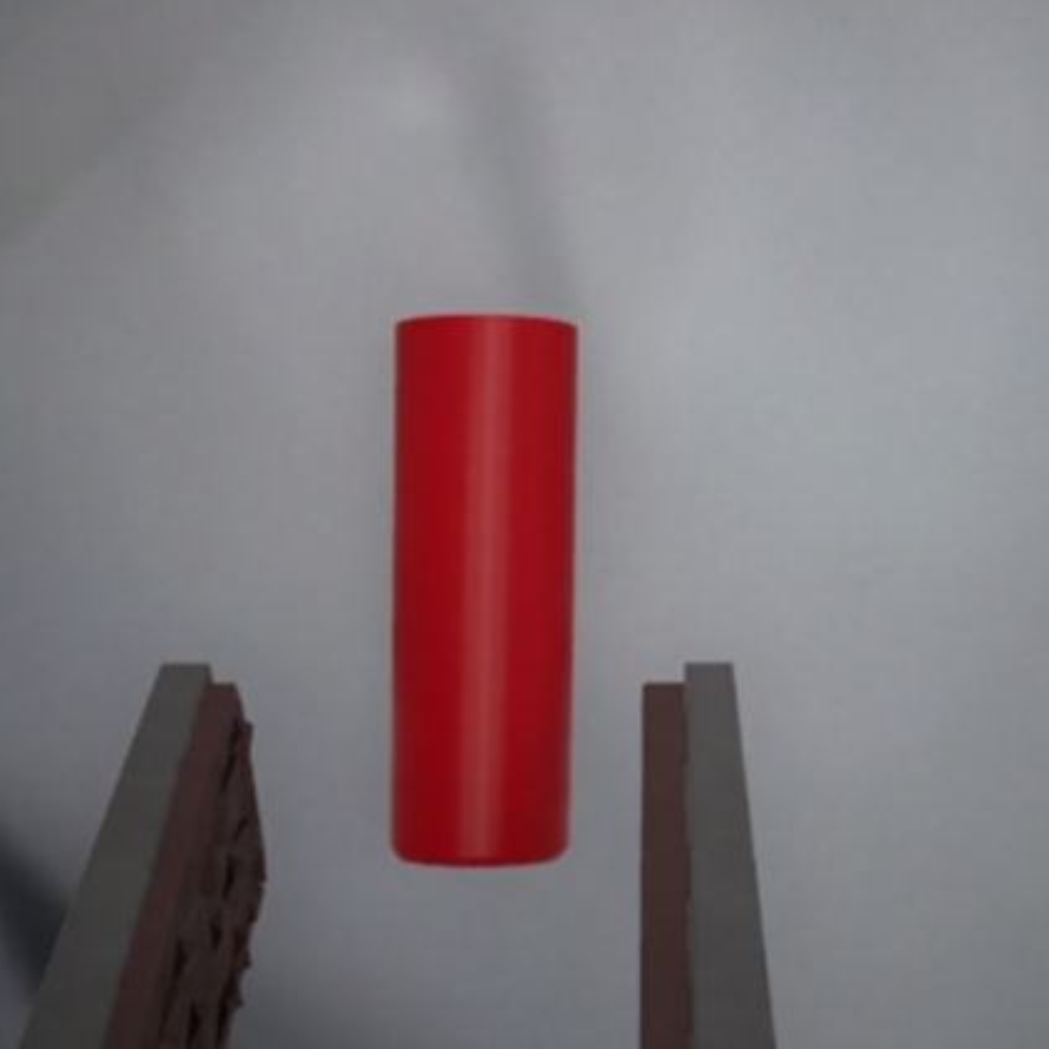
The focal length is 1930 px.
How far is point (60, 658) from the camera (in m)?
0.17
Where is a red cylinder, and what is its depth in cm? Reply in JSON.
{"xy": [455, 725], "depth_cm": 15.3}
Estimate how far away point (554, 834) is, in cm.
15.6
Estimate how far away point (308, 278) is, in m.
0.17
